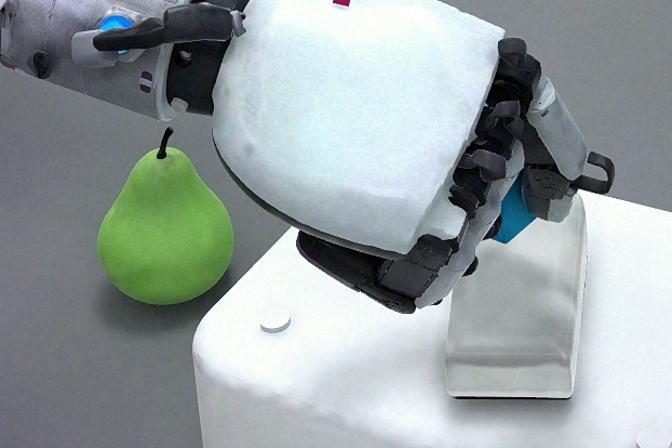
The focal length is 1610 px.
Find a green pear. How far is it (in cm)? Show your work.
Pixel: (189, 235)
Edge pixels: (126, 181), (200, 294)
Size in pixels = sqrt((200 - 126)^2 + (294 - 181)^2) = 135 px
True size: about 7.3 cm
Depth = focal length * true size / size in pixels = 1610 * 7.3 / 135 = 87.1 cm
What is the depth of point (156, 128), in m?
1.031
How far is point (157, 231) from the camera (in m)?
0.848
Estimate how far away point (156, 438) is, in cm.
80.4
